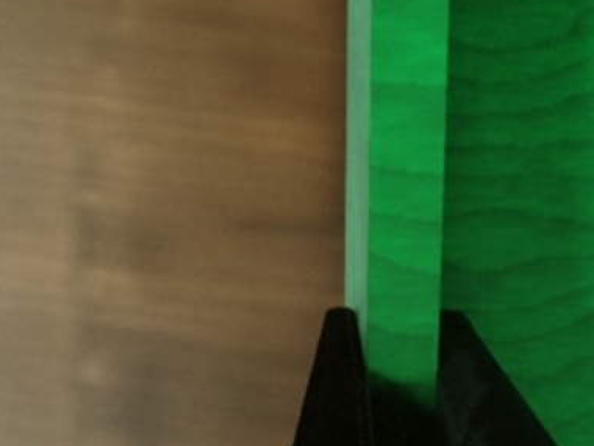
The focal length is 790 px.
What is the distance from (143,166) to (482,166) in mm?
55

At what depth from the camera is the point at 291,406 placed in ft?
0.458

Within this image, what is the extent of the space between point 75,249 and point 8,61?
0.108 feet

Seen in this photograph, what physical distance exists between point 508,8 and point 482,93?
0.50 inches

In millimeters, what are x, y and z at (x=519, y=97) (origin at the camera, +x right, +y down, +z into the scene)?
(33, -19, 118)

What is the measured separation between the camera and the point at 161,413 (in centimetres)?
14.0

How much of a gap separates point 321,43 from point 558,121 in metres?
0.039

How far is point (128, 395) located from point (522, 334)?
0.068 meters

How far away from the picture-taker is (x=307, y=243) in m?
0.134

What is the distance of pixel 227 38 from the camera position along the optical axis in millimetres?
129

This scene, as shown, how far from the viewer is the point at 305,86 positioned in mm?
130

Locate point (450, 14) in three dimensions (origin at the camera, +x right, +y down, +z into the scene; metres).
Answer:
(0.023, -0.031, 0.116)

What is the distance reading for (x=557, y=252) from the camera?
0.123 m

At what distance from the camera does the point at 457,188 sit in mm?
121

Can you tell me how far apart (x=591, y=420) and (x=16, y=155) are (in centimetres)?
10.4

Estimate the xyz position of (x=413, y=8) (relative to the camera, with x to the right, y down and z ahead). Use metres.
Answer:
(0.012, -0.022, 0.082)

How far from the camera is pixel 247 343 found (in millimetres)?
138

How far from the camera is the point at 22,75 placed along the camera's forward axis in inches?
5.13
